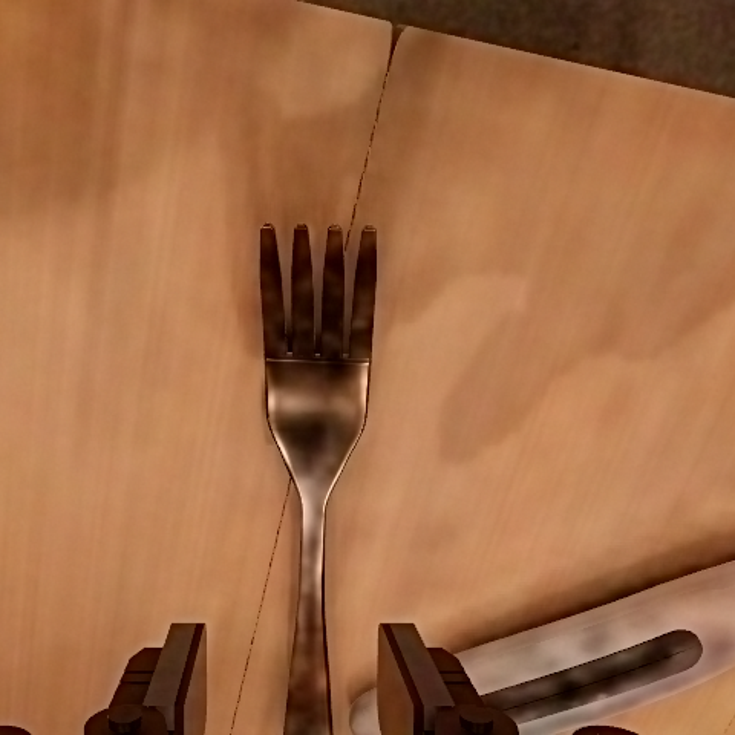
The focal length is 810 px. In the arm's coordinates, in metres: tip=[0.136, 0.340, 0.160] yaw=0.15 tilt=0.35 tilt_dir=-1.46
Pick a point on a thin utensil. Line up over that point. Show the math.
Thin utensil: at (307, 388)
Going straight down, the gripper lands at: (290, 500)
Gap right in the image ~ 0.003 m
Gap up in the image ~ 0.035 m
Image right, in the arm's axes = (cos(yaw), sin(yaw)) = (cos(0.15), sin(0.15)) = (0.989, 0.149)
Image up, in the arm's axes = (-sin(yaw), cos(yaw)) = (-0.149, 0.989)
Move = gap right * image right + gap up * image up = 0.003 * (0.989, 0.149) + 0.035 * (-0.149, 0.989) = (-0.002, 0.035) m
Goal = tip + move = (0.136, 0.340) + (-0.002, 0.035) = (0.134, 0.375) m
Distance to move = sqrt((-0.002)**2 + 0.035**2) = 0.035 m
Lined up to begin with (within 0.02 m)? 0.035 >= 0.02, so no
